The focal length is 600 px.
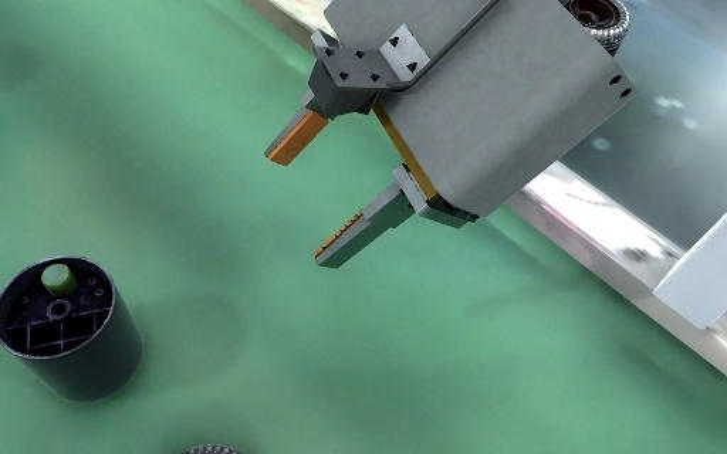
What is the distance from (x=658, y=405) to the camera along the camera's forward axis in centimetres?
38.9

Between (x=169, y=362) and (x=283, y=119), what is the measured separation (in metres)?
0.225

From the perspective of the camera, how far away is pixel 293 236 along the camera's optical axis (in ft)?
1.447

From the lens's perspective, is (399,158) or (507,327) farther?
(399,158)

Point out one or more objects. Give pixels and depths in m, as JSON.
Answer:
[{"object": "black housing", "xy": [73, 307], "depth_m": 0.330}]

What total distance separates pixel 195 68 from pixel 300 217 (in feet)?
0.618

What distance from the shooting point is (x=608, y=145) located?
0.487 m

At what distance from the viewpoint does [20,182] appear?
0.450 m

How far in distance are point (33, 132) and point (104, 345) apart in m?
0.245

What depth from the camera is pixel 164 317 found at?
0.397 m

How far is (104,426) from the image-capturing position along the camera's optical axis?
0.355 m

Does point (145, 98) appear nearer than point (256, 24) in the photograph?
Yes

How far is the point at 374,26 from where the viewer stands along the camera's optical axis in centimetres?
28.5

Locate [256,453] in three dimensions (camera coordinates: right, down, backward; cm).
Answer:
(-6.3, 13.4, -35.3)

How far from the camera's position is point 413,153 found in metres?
0.259

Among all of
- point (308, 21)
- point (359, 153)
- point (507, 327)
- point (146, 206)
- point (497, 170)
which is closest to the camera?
point (497, 170)

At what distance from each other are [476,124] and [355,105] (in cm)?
5.8

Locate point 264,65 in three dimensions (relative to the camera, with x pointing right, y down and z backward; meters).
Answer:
(-0.090, -0.147, -0.543)
